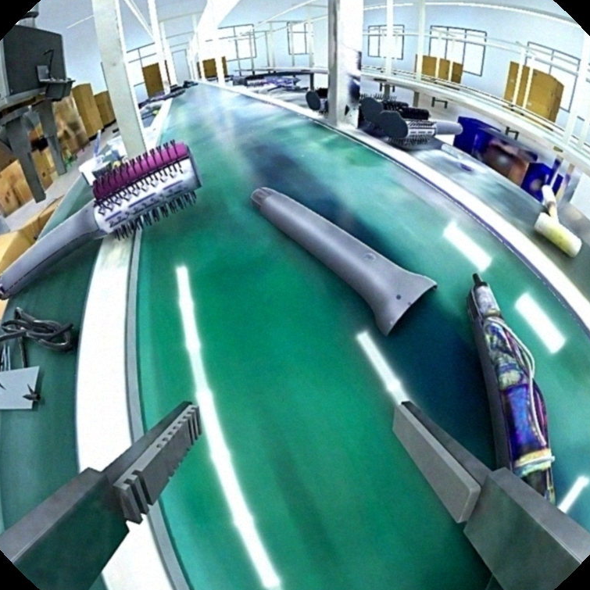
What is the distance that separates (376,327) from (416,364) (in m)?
0.04

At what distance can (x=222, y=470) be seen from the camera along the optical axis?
5.44 inches

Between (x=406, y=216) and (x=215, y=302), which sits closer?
(x=215, y=302)

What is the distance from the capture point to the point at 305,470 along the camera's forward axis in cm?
13.8

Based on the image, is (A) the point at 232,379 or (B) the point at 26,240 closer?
(A) the point at 232,379

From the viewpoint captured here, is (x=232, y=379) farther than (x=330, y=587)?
Yes

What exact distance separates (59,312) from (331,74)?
2.181 feet

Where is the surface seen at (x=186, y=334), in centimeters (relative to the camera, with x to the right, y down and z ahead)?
(-8.8, 3.2, 20.6)

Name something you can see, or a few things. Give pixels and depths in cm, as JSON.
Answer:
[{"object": "cover shell", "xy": [373, 284], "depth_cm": 20.9}]

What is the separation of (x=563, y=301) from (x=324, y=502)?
0.32 meters

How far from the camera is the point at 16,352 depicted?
18.4 cm

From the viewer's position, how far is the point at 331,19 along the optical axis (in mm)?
354

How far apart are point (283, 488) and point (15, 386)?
268mm

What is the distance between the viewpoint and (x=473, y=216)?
0.30 meters

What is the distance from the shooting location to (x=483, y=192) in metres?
0.34

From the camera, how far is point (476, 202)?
0.32 metres

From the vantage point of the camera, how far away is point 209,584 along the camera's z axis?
0.09m

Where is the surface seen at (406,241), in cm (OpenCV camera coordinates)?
(11.8, -5.6, 26.5)
